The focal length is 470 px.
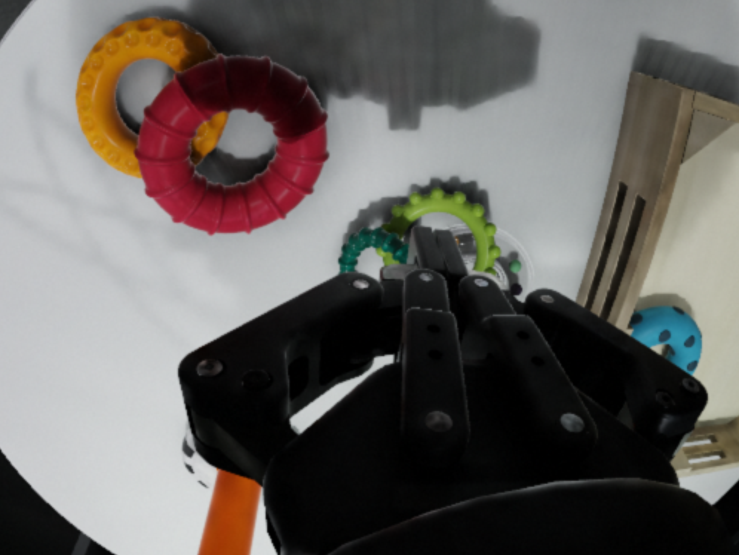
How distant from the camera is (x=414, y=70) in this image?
225mm

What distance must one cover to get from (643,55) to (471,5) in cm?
10.3

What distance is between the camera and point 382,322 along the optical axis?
123mm

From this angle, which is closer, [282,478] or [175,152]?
[282,478]

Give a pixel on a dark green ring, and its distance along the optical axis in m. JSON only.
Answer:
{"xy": [391, 242], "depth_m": 0.240}

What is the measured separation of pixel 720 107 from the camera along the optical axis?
177 mm

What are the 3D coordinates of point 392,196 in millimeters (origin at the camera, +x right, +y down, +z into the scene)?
(13, -45, 261)

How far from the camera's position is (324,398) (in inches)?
13.40

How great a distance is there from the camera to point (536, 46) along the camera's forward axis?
0.22 metres

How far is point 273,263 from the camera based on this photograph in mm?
282

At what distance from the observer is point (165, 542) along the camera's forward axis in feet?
1.56

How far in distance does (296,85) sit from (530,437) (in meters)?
0.18

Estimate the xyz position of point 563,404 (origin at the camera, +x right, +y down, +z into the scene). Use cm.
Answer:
(3.7, 2.4, 8.3)

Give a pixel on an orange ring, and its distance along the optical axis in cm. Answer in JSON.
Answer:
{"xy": [155, 42], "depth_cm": 19.2}

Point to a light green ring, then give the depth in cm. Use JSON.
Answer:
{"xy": [444, 205], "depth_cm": 24.8}

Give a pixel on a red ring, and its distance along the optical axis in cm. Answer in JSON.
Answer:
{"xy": [293, 94], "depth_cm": 19.9}

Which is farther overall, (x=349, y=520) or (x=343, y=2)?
(x=343, y=2)

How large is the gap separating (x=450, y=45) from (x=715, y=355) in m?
0.33

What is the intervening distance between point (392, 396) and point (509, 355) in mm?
27

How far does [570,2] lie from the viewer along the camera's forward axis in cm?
20.4
